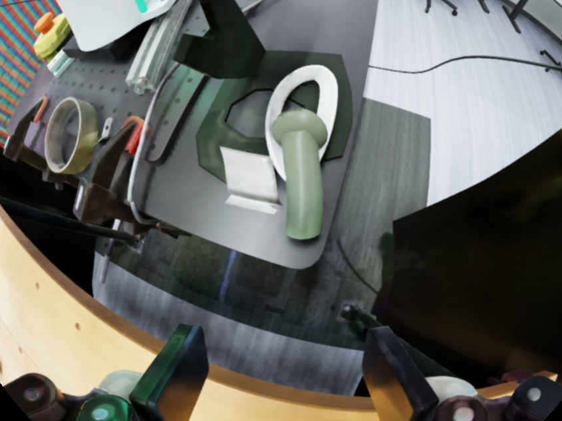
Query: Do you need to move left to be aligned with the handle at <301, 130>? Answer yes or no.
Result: No.
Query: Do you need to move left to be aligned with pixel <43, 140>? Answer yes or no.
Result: Yes.
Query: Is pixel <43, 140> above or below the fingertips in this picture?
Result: Above.
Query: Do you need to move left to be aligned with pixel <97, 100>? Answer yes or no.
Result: Yes.
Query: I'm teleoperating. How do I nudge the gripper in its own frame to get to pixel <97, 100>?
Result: 8.7 inches to the left / 5.7 inches up / 5.8 inches forward.
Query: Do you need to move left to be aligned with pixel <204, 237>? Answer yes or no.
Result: Yes.
